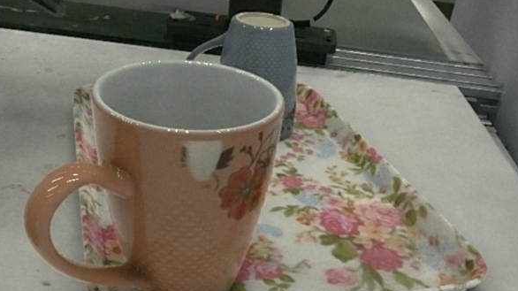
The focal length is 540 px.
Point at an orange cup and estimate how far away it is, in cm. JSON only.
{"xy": [210, 197], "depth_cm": 22.0}
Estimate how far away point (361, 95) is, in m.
0.561
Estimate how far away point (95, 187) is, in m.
0.349
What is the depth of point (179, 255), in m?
0.238
